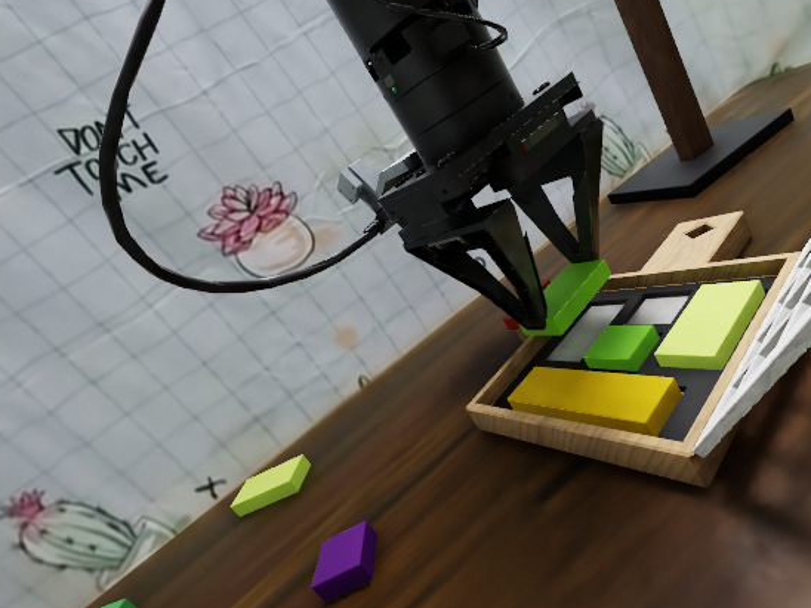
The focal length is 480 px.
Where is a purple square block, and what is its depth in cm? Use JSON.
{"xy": [347, 558], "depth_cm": 22.6}
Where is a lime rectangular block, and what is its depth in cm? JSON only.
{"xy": [267, 484], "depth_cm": 34.1}
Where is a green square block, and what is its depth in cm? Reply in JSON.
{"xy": [622, 349], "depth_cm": 23.8}
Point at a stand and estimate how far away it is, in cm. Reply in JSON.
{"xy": [711, 161], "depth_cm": 39.0}
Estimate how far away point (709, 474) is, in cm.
16.8
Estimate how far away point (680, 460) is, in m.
0.168
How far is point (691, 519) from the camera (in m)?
0.162
